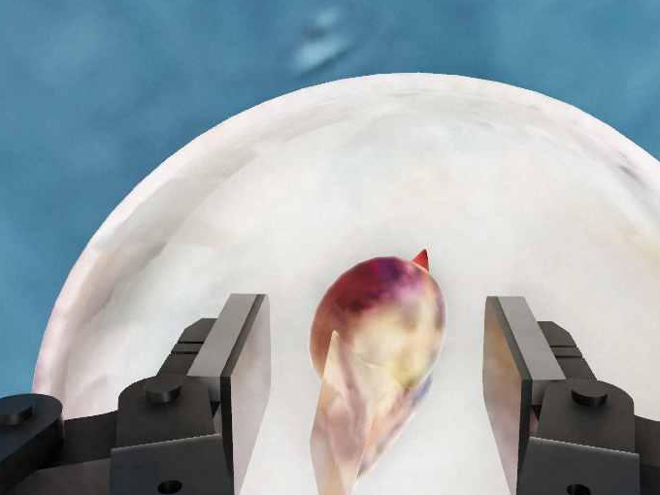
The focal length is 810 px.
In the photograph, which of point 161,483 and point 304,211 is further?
point 304,211

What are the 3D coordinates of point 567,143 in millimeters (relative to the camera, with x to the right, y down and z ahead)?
(38, -17, 127)

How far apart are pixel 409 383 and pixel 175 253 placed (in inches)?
2.14

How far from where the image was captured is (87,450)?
0.370ft

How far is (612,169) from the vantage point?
0.124 meters

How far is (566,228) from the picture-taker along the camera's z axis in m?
0.152

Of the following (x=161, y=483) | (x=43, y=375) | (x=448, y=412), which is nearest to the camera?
(x=161, y=483)

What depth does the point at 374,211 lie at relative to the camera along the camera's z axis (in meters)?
0.167

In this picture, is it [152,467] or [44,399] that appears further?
[44,399]

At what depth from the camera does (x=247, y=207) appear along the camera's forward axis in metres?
0.157

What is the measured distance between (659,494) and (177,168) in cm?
8.0

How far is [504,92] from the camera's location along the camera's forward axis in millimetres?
113

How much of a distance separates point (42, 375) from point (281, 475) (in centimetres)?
6.3

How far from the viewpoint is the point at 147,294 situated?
0.153 m

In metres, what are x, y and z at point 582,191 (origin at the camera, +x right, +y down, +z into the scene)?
(0.044, -0.010, 0.140)

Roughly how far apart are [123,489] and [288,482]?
0.093 m

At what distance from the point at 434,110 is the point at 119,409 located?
6.7 cm

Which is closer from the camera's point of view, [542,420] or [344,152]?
[542,420]

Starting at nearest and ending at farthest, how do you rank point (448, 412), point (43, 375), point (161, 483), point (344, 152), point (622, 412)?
point (161, 483) → point (622, 412) → point (43, 375) → point (344, 152) → point (448, 412)

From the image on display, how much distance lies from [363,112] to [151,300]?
5.5 cm

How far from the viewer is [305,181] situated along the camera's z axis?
0.518 ft

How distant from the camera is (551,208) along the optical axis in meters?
0.150

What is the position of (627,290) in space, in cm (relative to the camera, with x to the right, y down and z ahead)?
(5.5, 0.8, 14.8)
